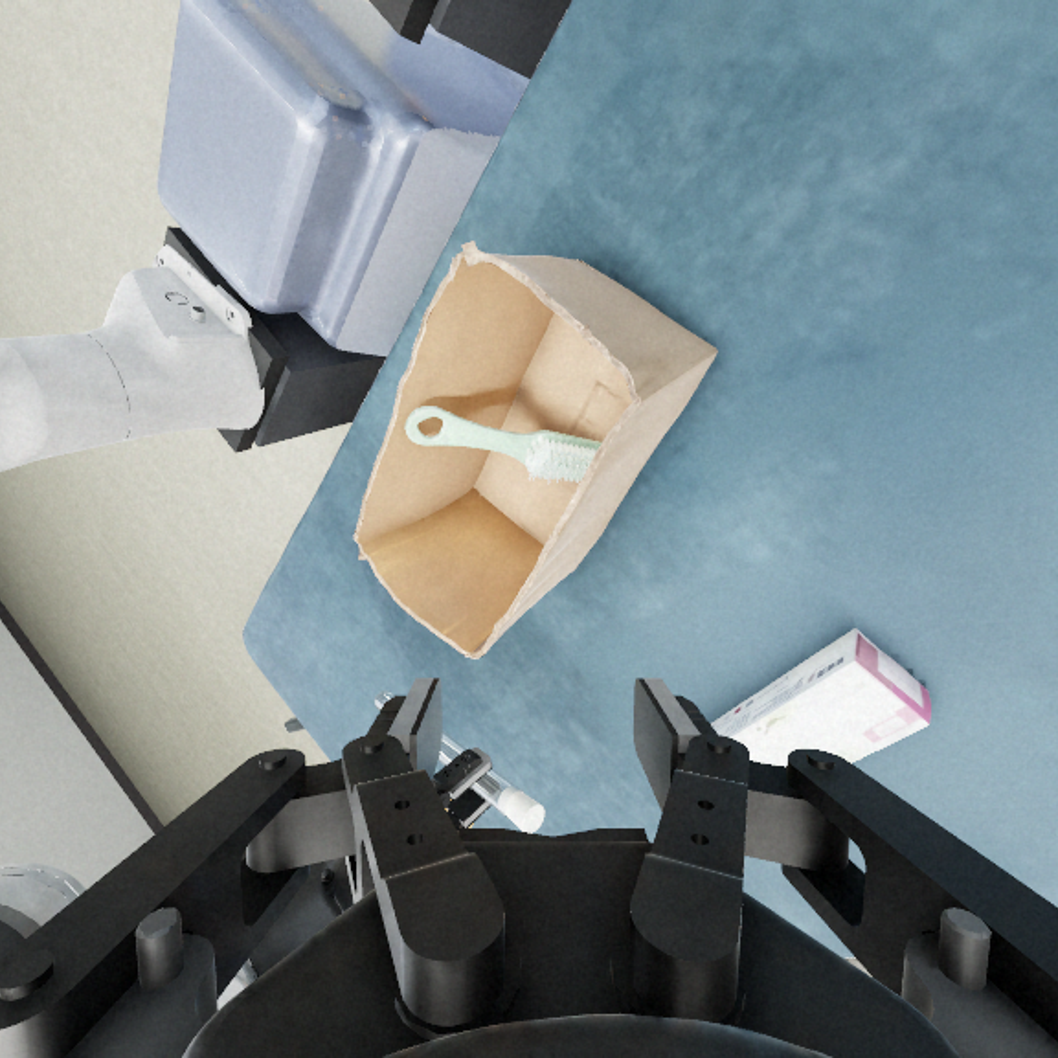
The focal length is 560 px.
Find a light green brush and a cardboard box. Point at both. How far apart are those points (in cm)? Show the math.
Light green brush: at (561, 460), depth ≈ 42.4 cm
Cardboard box: at (574, 340), depth ≈ 43.7 cm
Gap across the image ≈ 9.6 cm
Depth gap = 43.7 - 42.4 = 1.3 cm
Straight-line distance = √(gap across the image² + depth gap²) = √(9.6² + 1.3²) = 9.7 cm
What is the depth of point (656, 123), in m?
0.362
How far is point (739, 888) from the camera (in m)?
0.068
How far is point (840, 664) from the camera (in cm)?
38.5
